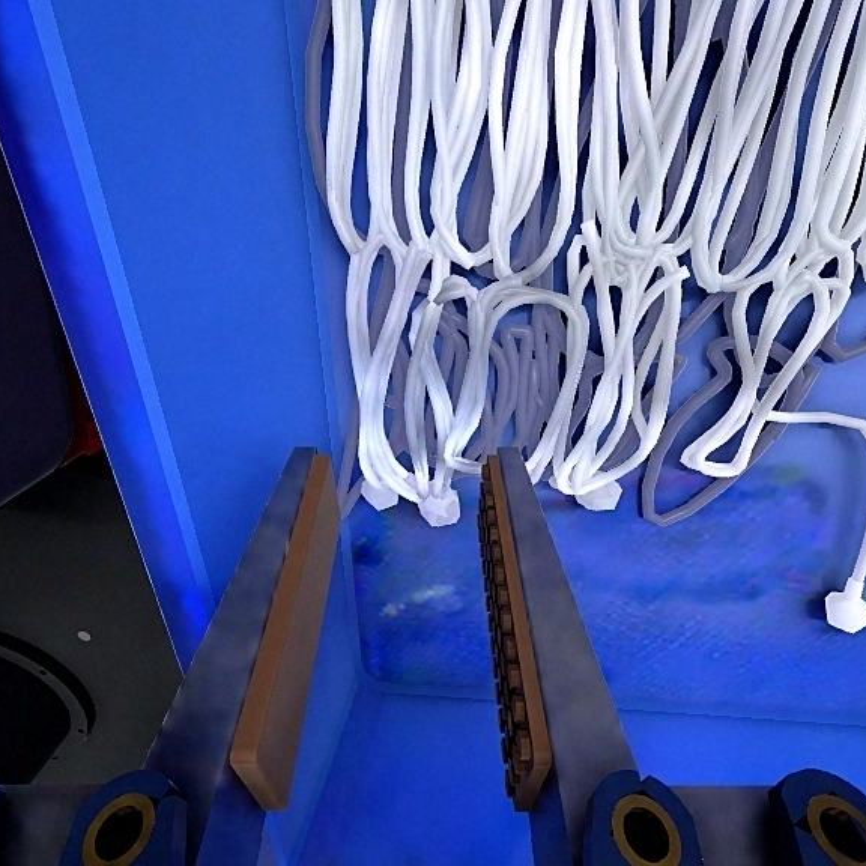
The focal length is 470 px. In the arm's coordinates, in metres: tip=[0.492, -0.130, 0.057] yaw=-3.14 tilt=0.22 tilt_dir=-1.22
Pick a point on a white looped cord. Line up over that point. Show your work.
White looped cord: at (844, 609)
Where the gripper would land: (430, 379)
Offset right in the image ≈ 0.170 m
Offset up in the image ≈ -0.095 m
Image right, in the arm's axes = (cos(yaw), sin(yaw)) = (cos(-3.14), sin(-3.14)) = (-1.000, -0.002)
Image up, in the arm's axes = (-sin(yaw), cos(yaw)) = (0.002, -1.000)
Move = offset right * image right + offset up * image up = 0.170 * (-1.000, -0.002) + (-0.095) * (0.002, -1.000) = (-0.170, 0.095) m
New position = tip + move = (0.492, -0.130) + (-0.170, 0.095) = (0.322, -0.035) m
Distance to move = sqrt((-0.170)^2 + 0.095^2) = 0.195 m
Lined up before moving (within 0.02 m)? 0.195 >= 0.02, so no
